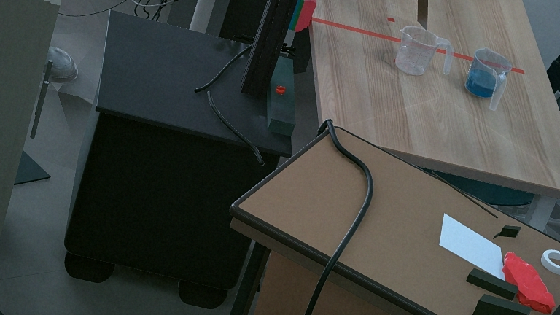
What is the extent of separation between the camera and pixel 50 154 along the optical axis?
4.917 meters

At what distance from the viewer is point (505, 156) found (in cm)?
403.7

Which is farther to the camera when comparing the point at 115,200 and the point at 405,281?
the point at 115,200

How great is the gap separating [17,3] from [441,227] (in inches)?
37.41

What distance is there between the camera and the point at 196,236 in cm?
438.5

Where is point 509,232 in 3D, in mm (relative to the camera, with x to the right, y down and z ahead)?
(462, 152, 3696)

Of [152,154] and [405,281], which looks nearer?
[405,281]

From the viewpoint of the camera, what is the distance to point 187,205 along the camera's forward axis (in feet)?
14.242

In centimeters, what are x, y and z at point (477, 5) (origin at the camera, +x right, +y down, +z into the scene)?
(50.6, -39.0, 470.7)

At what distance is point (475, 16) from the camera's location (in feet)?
15.240

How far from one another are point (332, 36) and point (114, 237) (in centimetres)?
70.6

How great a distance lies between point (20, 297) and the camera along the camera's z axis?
433.8 centimetres

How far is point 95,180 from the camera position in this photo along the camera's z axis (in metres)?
4.303

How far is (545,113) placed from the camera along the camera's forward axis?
4.281 metres

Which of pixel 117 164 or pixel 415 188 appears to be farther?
pixel 117 164

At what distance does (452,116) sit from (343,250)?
2.507 feet

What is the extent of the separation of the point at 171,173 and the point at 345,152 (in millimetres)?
653

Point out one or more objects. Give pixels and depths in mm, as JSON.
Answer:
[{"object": "grey metal plate", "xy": [422, 17], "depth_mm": 4205}, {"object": "clear beaker", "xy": [482, 71], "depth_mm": 4208}]
